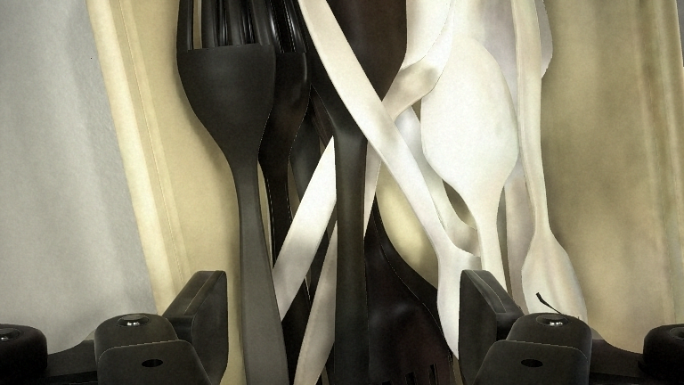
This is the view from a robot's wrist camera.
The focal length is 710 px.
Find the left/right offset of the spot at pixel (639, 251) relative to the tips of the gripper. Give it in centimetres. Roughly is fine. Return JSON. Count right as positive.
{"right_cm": 9}

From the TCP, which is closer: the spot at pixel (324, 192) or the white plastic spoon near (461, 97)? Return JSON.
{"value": "spot at pixel (324, 192)"}

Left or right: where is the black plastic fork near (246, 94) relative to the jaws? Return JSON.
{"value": "left"}

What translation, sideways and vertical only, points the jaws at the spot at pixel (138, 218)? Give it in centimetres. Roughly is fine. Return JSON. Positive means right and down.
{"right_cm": -6, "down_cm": -2}

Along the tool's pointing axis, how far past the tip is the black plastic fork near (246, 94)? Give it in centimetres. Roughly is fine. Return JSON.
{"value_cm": 5}

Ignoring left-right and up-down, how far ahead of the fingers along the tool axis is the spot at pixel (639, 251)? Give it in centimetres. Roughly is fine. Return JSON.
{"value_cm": 5}

